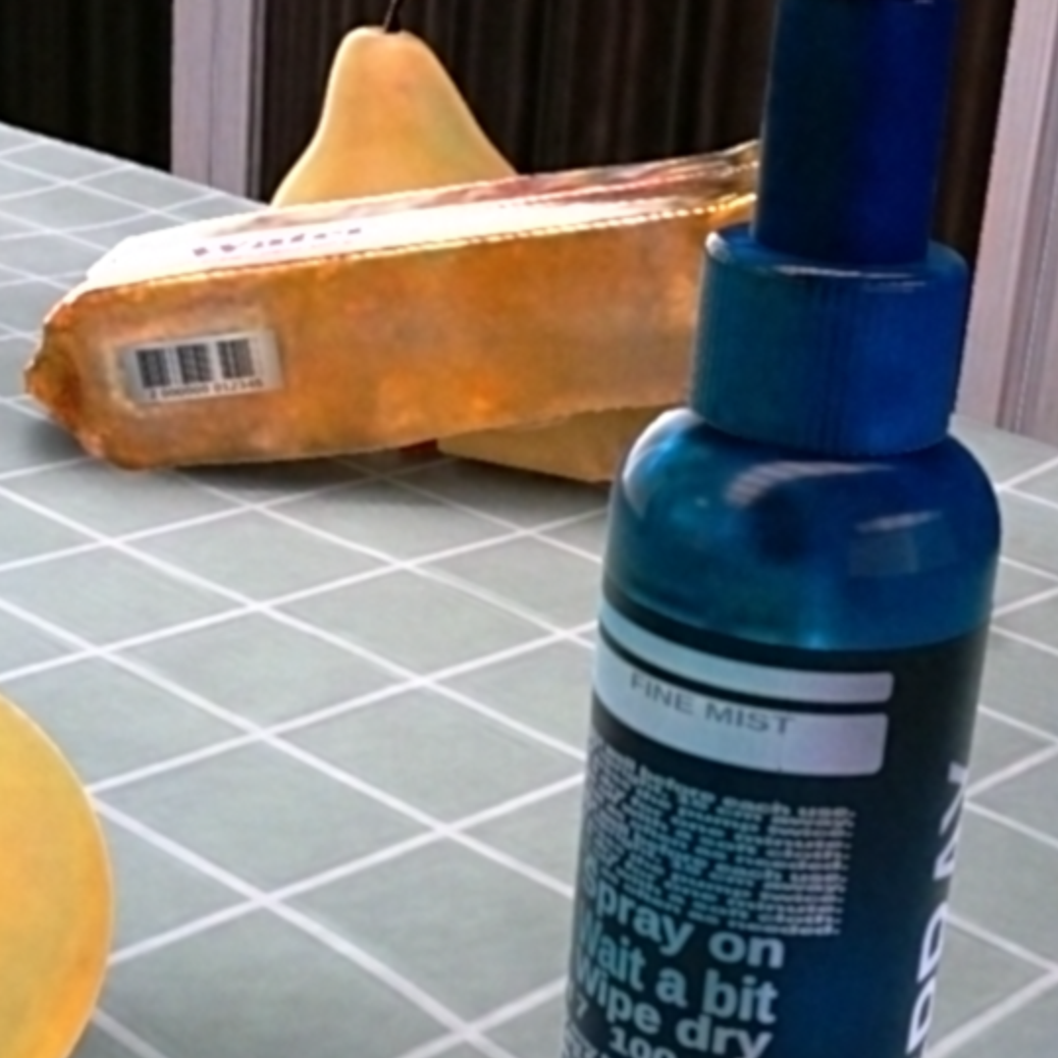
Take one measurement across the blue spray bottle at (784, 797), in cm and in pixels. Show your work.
Physical span ≈ 3.9 cm
Edges: (585, 776), (959, 817)
Span in pixels = √((959 − 585)² + (817 − 776)²) = 376 px
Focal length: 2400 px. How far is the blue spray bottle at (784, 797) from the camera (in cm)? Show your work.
Distance = focal length × physical span / span in pixels = 2400 × 3.9 / 376 = 24.9 cm
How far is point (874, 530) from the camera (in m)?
0.23
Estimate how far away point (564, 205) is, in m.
0.53
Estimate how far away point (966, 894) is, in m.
0.39
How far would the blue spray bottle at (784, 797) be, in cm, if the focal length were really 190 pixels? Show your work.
Distance = focal length × physical span / span in pixels = 190 × 3.9 / 376 = 2.0 cm
